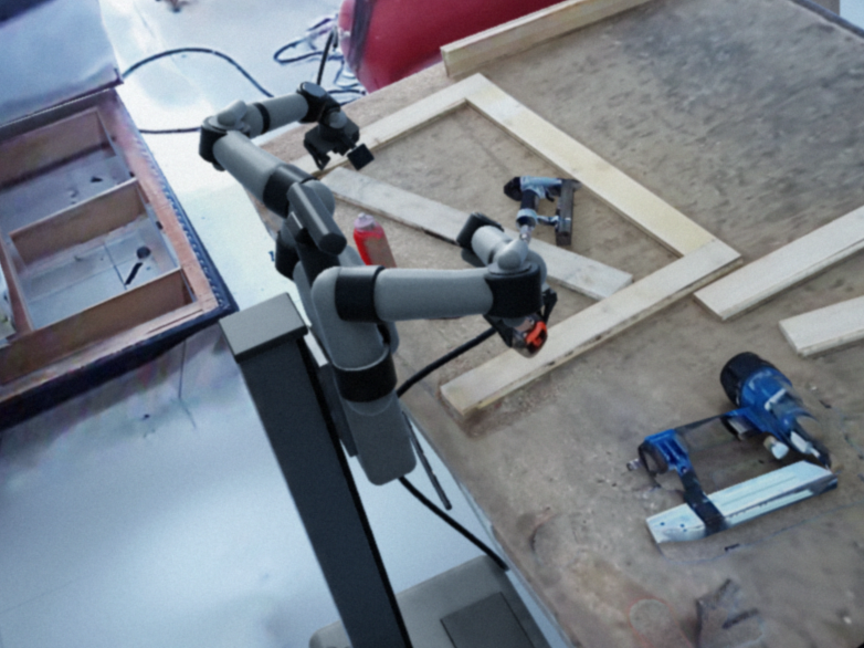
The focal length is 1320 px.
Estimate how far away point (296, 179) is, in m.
2.188
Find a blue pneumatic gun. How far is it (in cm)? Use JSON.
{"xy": [689, 520], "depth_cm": 205.1}
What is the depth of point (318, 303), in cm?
197.6
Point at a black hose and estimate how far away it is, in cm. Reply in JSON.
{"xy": [413, 490], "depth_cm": 271.2}
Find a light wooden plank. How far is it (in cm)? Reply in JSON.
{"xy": [398, 208], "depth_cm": 288.4}
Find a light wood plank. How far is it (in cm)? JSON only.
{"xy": [562, 14], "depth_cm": 328.3}
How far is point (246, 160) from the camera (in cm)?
225.7
